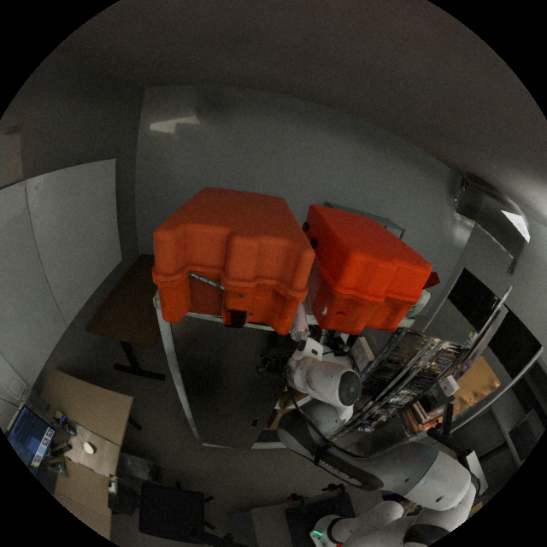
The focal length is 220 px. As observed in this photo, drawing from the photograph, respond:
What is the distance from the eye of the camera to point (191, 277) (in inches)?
18.69

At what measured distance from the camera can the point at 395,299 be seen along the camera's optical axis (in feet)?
1.757

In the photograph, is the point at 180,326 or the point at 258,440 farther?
the point at 258,440

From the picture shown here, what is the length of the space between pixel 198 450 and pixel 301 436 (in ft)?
6.095

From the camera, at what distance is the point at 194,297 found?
506mm

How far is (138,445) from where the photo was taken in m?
1.258

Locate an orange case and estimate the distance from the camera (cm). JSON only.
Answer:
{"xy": [226, 234], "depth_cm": 43.2}

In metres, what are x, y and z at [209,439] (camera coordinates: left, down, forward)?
(0.499, 1.303, 1.293)

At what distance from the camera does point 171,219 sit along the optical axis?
42.2 cm

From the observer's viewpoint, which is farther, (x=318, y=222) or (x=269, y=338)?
(x=318, y=222)

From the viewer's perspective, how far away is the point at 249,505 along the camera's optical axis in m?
1.048

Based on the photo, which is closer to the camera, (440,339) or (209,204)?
(209,204)

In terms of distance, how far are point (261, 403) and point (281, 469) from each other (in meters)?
1.325

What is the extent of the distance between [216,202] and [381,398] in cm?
120.6

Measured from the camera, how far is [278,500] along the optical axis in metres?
1.123

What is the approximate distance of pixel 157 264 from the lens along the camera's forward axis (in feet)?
1.299

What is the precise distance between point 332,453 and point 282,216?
1.865 feet

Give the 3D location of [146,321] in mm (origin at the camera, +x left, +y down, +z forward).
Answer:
(1171, 445, 1725)
